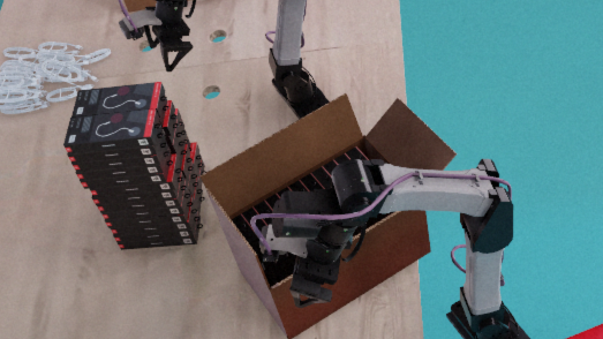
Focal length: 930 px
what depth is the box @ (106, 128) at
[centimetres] 185
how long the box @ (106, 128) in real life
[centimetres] 19
